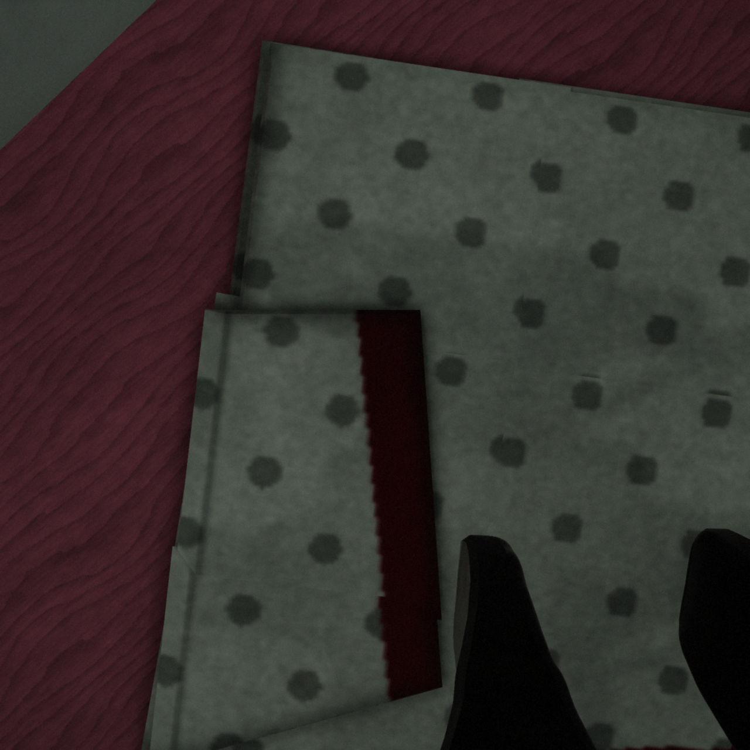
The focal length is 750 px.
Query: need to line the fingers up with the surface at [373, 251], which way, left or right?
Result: left
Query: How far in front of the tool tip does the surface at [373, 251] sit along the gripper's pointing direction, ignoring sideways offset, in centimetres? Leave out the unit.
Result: 9.5
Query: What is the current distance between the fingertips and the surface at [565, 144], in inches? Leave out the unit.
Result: 4.8
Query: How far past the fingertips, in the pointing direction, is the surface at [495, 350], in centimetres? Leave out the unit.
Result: 8.6
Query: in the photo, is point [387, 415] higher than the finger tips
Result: yes
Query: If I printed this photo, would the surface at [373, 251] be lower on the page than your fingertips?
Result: no
